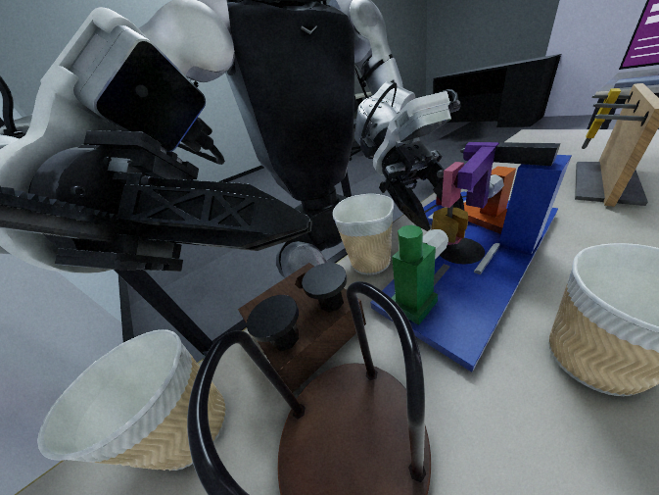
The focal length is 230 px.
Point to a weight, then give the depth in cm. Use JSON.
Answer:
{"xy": [438, 222], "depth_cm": 24.3}

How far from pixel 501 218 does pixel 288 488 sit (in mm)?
348

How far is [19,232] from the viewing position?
101 millimetres

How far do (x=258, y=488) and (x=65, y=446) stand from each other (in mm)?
113

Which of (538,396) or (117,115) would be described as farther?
(538,396)

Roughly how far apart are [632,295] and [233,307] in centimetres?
156.7

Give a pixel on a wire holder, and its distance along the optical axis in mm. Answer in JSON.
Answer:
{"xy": [352, 476], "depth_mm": 143}

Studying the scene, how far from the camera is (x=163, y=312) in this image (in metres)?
0.93

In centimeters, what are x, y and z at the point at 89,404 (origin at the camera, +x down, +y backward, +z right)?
(10.4, -16.6, -15.6)

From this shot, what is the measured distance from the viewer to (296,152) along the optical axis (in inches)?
16.51

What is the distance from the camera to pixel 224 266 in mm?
1860

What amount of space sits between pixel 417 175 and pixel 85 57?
0.960ft

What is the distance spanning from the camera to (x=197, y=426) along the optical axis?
0.08 metres

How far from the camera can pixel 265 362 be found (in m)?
0.14

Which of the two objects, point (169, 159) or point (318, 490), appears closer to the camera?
point (169, 159)

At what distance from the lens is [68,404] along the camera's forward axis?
0.16m

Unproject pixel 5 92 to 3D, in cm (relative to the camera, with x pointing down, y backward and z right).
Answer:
(-10.9, -18.1, -22.6)

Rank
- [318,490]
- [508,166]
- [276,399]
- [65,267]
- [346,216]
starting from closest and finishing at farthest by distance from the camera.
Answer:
[65,267], [318,490], [276,399], [346,216], [508,166]

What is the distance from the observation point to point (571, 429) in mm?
137
